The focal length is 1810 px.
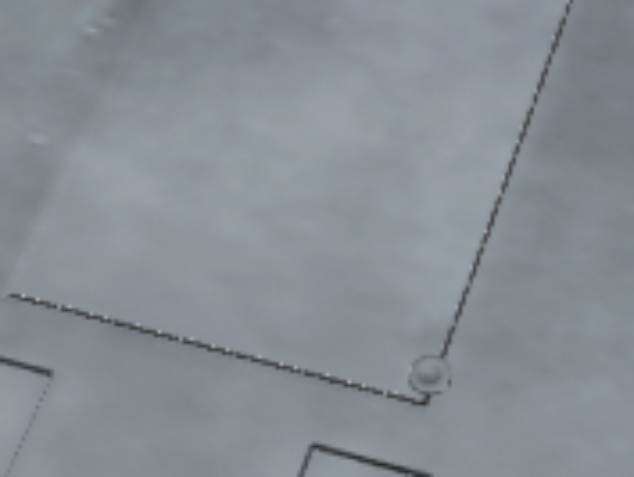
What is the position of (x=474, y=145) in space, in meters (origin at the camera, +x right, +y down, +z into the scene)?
(0.016, -0.009, 0.179)

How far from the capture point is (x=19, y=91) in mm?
189

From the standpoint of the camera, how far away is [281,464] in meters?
0.16

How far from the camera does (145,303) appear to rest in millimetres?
174

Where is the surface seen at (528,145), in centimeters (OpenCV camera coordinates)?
(2.1, -0.9, 17.8)

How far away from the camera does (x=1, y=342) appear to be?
17.4 cm

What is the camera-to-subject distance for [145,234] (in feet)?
0.58

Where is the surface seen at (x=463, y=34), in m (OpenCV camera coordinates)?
(0.015, -0.021, 0.186)

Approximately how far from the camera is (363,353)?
16.8cm

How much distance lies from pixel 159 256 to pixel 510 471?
41 millimetres

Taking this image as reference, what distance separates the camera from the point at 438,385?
16.5 centimetres

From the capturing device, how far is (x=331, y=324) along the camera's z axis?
0.559 ft

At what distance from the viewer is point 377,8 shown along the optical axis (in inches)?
7.44
